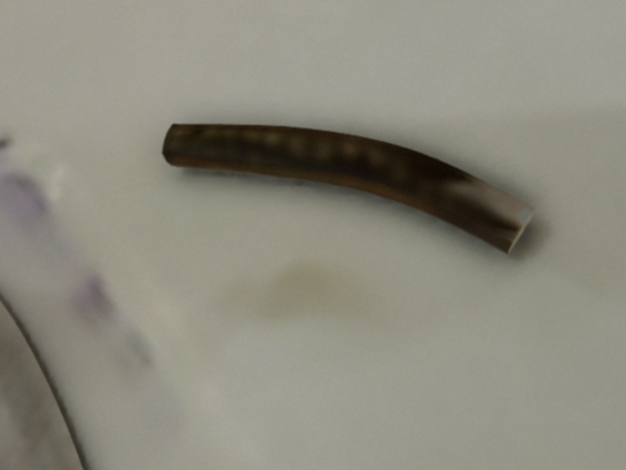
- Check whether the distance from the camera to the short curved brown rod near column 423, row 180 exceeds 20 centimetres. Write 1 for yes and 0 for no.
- 0
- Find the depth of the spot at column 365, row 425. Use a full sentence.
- Judging by eye, the spot at column 365, row 425 is 8.6 centimetres from the camera.
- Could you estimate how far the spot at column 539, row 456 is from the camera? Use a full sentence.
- In camera coordinates, the spot at column 539, row 456 has a depth of 7.6 centimetres.
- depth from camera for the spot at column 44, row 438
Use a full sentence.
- In this image, the depth of the spot at column 44, row 438 is roughly 9.5 centimetres.
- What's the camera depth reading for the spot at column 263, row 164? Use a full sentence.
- The spot at column 263, row 164 sits 10.4 centimetres from the camera.
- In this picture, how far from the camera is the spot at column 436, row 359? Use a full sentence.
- Looking through the camera, the spot at column 436, row 359 is about 8.6 centimetres away.
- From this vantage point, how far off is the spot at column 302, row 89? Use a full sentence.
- The photo places the spot at column 302, row 89 at a depth of 11.8 centimetres.
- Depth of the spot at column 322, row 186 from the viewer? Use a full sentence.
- The spot at column 322, row 186 has a depth from the camera of 10.7 centimetres.
